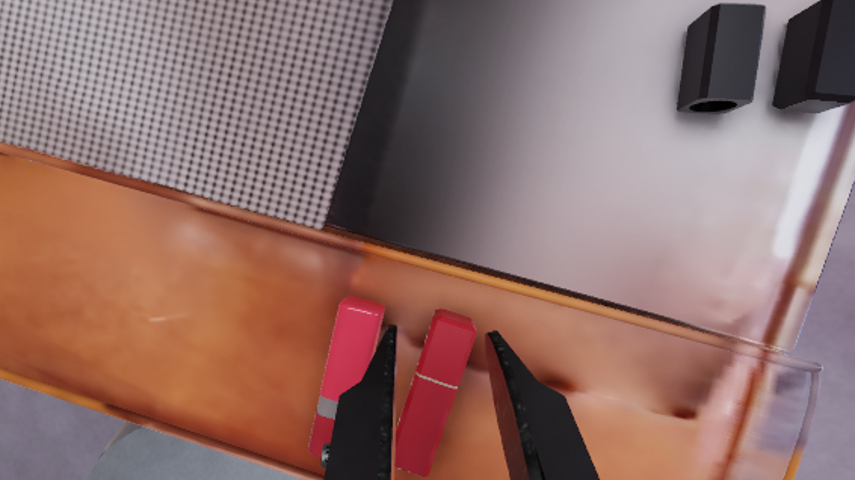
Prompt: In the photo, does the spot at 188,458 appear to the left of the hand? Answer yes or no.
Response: Yes.

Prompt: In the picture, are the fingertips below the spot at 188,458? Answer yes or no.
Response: No.

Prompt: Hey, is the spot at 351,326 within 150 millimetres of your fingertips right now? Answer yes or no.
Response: Yes.

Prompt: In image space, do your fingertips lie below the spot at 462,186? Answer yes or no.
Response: Yes.

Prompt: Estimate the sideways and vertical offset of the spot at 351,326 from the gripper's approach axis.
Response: Left by 37 millimetres / down by 32 millimetres.

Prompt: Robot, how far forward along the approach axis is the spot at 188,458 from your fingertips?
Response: ~161 millimetres.

